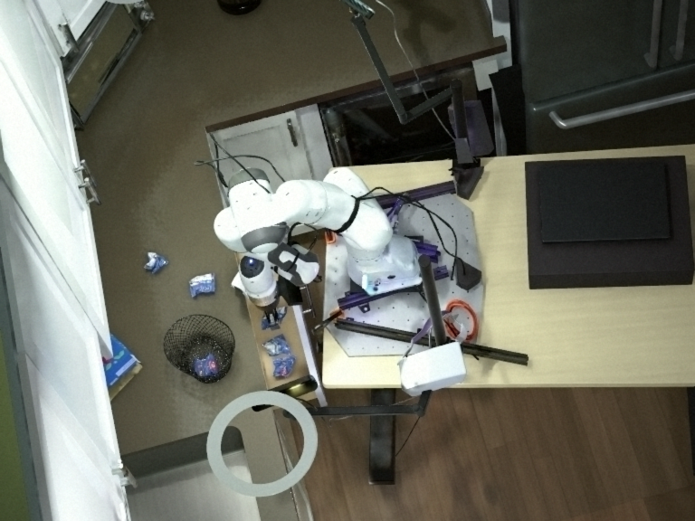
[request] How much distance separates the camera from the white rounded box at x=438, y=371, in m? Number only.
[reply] 4.08
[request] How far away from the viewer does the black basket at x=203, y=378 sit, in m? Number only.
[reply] 4.36
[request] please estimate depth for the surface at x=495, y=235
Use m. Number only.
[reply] 4.58
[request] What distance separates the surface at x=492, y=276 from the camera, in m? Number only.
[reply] 4.52
